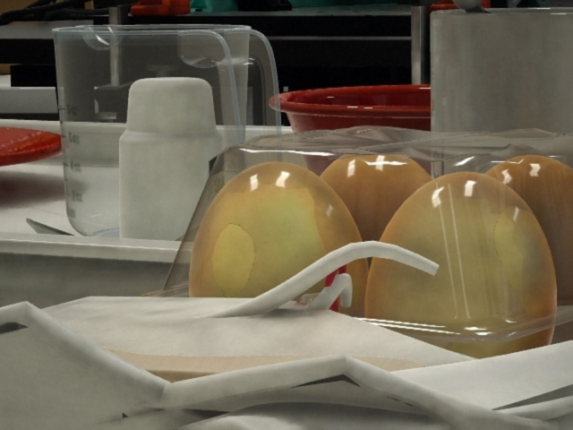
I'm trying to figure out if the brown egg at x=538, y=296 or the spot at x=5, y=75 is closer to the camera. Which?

The brown egg at x=538, y=296.

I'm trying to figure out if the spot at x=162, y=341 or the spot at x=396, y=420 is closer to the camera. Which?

The spot at x=396, y=420.

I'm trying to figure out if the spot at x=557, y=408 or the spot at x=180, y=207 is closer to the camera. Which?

The spot at x=557, y=408.

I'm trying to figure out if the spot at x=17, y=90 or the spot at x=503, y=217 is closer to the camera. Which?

The spot at x=503, y=217.

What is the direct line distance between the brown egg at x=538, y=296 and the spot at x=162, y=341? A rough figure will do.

Around 4 inches.

